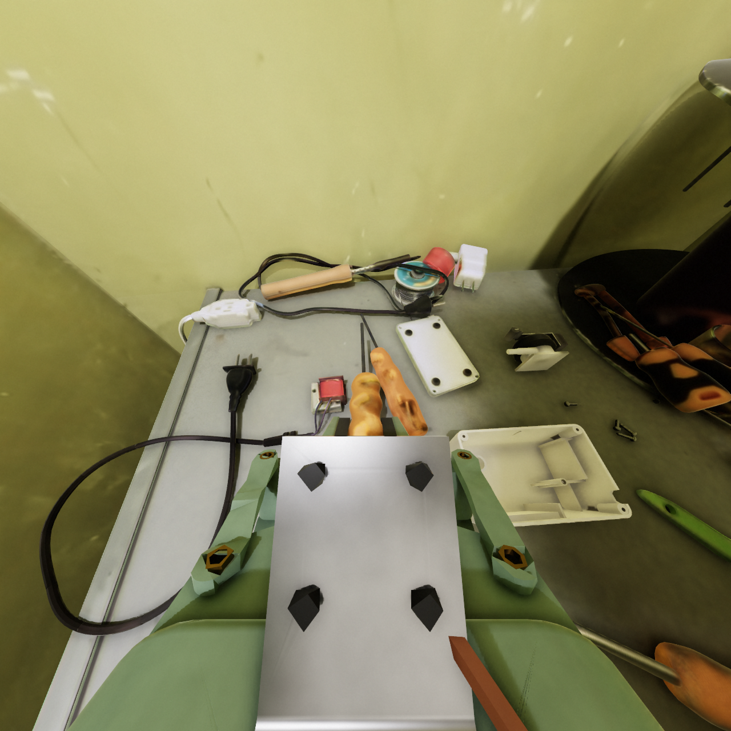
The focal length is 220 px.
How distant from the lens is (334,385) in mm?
200

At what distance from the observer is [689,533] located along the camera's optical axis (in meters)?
0.158

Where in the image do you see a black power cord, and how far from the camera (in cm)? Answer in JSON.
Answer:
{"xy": [236, 376], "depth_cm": 20.6}

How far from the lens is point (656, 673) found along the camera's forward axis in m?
0.117

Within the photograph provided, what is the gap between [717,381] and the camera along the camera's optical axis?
0.196m

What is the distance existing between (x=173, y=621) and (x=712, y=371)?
1.270 ft

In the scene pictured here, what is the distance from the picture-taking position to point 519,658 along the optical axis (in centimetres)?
3.6

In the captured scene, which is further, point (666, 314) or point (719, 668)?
point (666, 314)

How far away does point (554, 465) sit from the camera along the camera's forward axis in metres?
0.173

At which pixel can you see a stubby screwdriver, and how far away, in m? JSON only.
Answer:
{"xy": [664, 361], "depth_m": 0.207}

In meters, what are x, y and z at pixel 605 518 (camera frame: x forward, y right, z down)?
(0.129, 0.141, 0.089)

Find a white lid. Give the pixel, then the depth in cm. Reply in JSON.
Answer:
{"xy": [440, 360], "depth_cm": 23.1}

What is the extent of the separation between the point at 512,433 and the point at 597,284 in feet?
0.916

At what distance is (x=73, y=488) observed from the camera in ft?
0.550

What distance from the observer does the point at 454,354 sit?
9.26 inches

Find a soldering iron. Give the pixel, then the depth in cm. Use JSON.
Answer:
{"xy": [317, 278], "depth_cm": 27.9}

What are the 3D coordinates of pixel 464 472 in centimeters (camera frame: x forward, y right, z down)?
(8.8, 4.0, 4.3)

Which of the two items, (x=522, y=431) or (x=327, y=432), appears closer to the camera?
(x=327, y=432)

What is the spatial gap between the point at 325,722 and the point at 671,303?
40.8 cm

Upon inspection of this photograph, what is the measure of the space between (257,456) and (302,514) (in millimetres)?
79
